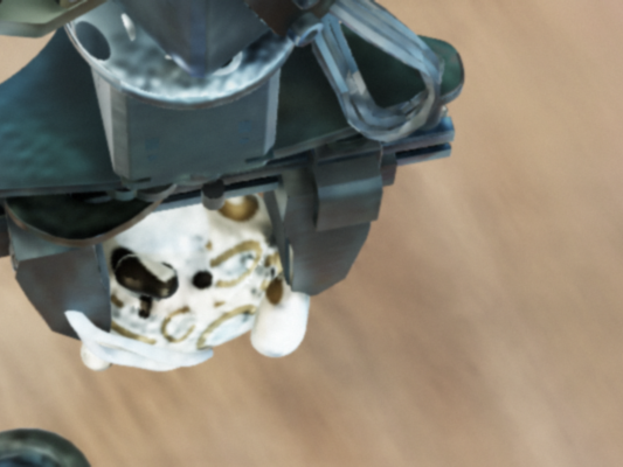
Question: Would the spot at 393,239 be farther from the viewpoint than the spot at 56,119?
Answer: yes

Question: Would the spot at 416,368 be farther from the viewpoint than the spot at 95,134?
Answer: yes

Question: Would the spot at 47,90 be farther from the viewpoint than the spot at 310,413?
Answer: no

